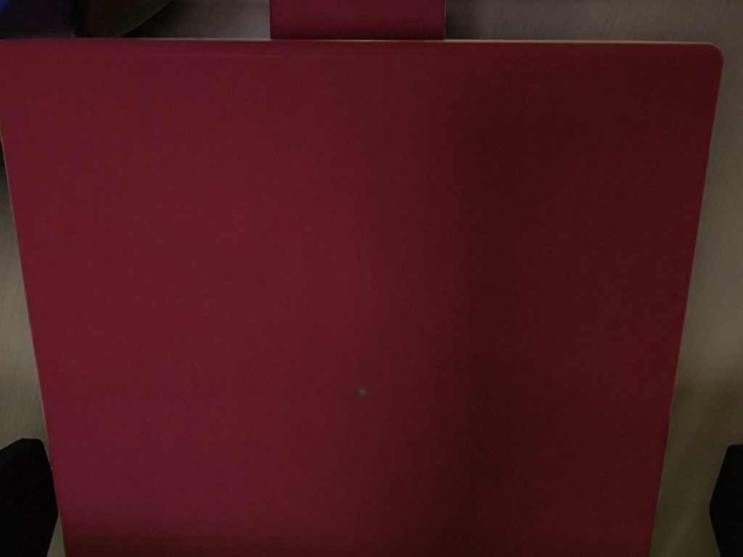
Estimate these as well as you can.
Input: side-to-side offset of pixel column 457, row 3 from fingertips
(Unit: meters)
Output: Roughly 0.011 m to the right.
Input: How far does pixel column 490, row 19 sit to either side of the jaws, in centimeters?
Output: I'd say 1.6 cm to the right.
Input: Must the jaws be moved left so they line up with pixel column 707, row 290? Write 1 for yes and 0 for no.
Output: 0
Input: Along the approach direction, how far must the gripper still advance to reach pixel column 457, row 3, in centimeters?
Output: Approx. 3.8 cm.
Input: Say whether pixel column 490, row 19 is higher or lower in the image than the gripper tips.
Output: In the image, pixel column 490, row 19 appears higher than the gripper tips.
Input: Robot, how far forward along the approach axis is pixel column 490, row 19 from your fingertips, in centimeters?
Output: Approximately 3.7 cm.
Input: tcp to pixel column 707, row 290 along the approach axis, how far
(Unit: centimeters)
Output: 2.8 cm or so.
